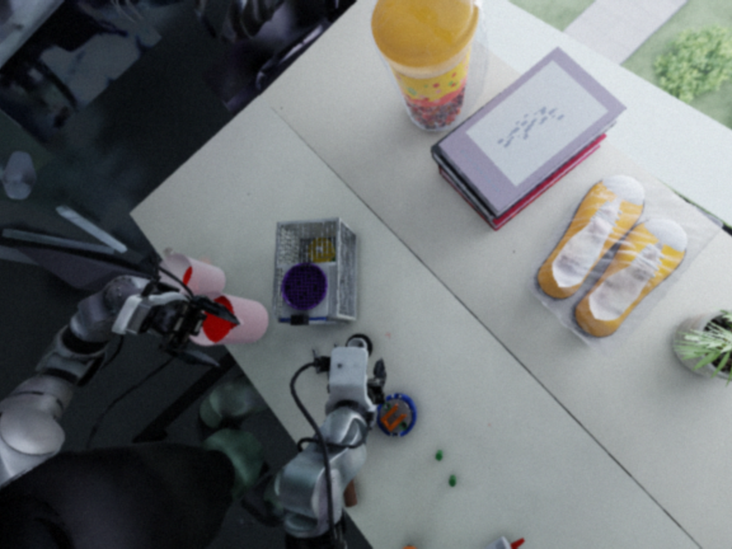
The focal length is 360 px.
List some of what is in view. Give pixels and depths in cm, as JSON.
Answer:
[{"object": "orange shoes", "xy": [591, 278], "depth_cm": 49.7}, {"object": "grey book", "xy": [441, 160], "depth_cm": 62.4}, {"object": "cage", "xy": [324, 281], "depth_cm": 61.0}, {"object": "green potted plant", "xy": [713, 342], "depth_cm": 29.3}]

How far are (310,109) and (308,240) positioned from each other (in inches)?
11.89

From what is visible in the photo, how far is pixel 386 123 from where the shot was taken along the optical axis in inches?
29.40

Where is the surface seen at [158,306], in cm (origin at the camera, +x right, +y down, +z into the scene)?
(-26.9, 4.3, 51.5)

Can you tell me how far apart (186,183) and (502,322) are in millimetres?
745

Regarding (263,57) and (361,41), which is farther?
(263,57)

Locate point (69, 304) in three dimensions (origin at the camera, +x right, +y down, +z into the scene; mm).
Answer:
(-1407, 145, 1936)

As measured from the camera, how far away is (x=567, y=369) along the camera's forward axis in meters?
0.564

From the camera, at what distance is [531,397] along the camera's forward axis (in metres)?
0.573

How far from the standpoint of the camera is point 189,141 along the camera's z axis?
192.7cm

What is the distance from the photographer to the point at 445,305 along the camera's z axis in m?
0.643

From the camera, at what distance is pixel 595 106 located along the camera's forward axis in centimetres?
52.6

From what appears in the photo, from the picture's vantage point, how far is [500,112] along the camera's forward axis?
1.873 feet

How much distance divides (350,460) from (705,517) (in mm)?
552

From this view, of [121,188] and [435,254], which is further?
[121,188]

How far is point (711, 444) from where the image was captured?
19.10 inches

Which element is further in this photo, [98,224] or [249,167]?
[98,224]

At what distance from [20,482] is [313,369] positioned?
14.82 inches
